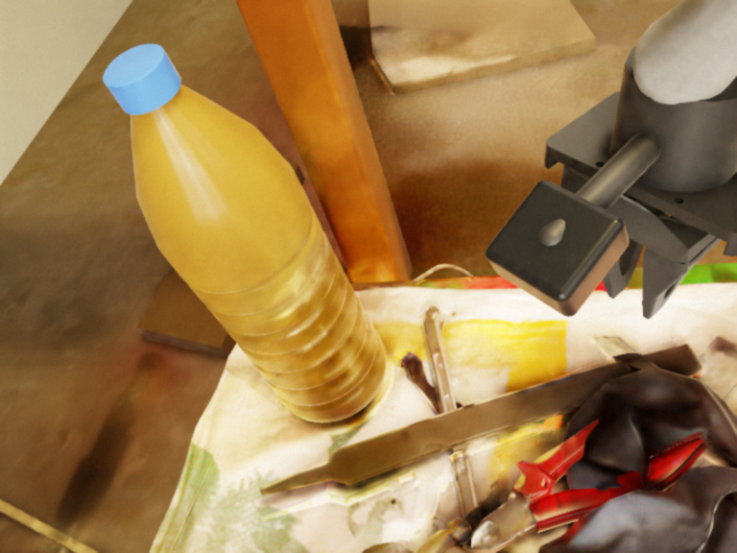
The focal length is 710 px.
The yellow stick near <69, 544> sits 86.1 centimetres from the camera.
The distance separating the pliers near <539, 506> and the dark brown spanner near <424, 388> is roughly 11.9 centimetres.
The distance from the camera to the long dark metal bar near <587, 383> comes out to 46.2 centimetres.
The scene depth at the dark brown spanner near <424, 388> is 50.1 centimetres.
